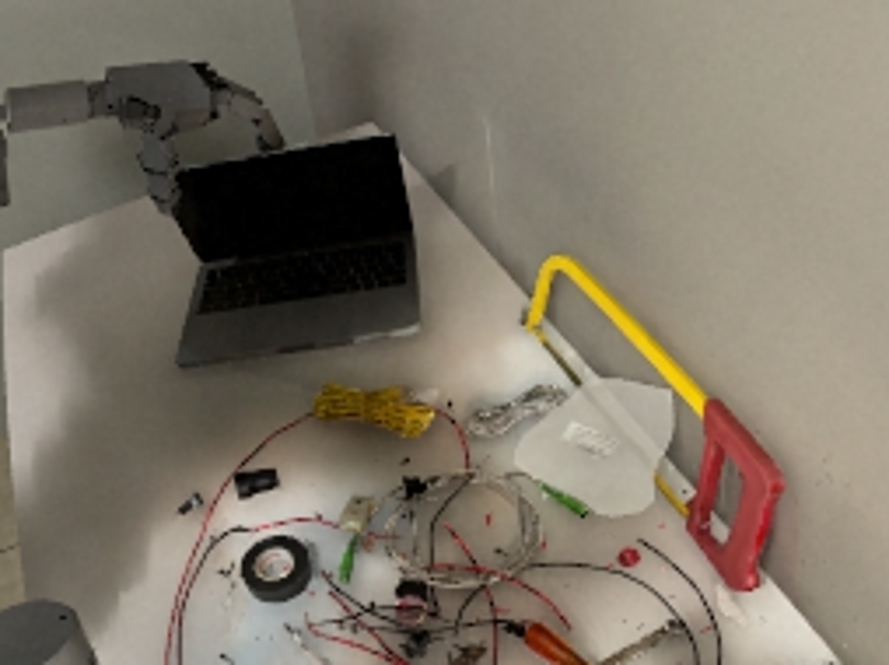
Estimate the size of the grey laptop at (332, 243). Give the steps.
Actual size: about 30.0 cm
Opposite edges: (199, 266), (412, 231)
Apparent size = sqrt((412 - 199)^2 + (266 - 231)^2) = 216 px
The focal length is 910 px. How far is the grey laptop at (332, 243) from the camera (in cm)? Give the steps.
Depth = focal length * actual size / apparent size = 910 * 30.0 / 216 = 126.4 cm
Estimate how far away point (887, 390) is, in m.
0.575
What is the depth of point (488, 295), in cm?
112.6
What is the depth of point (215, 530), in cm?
87.8
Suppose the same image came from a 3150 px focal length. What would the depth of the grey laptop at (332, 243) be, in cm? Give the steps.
Depth = focal length * actual size / apparent size = 3150 * 30.0 / 216 = 437.5 cm
